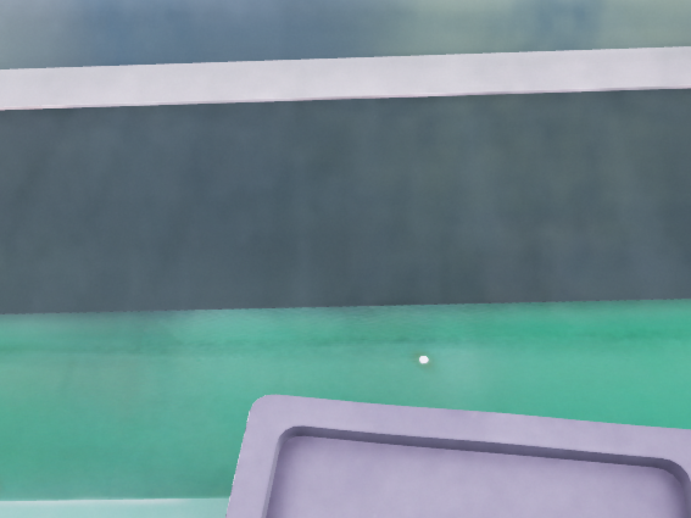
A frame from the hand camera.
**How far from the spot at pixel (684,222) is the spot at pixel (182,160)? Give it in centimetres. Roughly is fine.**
32 centimetres.

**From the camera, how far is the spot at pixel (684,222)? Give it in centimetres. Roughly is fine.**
41 centimetres.

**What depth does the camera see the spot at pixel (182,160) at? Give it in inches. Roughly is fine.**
18 inches.

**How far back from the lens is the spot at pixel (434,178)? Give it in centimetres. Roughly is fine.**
45 centimetres.

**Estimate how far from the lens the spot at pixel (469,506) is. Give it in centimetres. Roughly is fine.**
23 centimetres.

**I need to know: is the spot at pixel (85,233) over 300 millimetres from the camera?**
Yes.

